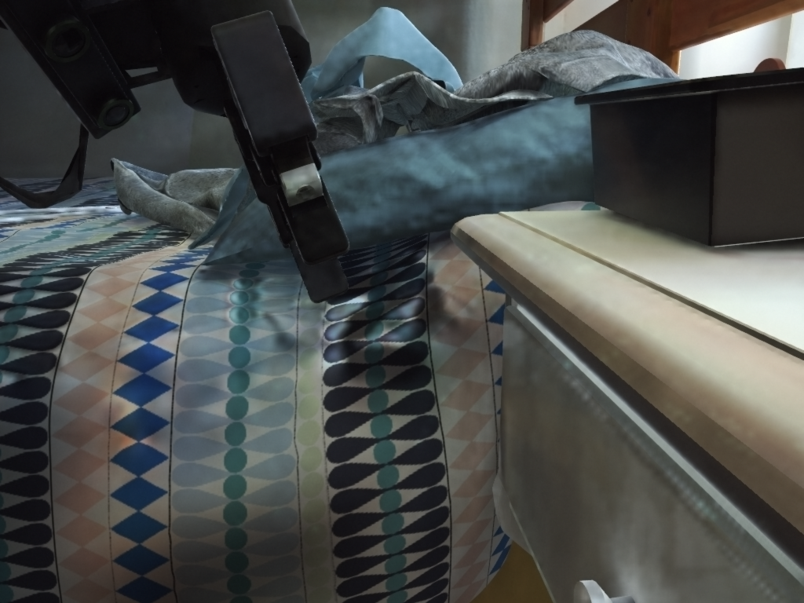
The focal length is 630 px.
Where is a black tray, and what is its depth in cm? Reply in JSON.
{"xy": [706, 155], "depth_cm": 25.6}
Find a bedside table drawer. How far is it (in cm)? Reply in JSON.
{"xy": [557, 465], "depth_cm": 31.2}
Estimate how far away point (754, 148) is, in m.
0.250
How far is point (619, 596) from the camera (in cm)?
24.2
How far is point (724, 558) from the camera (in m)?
0.172
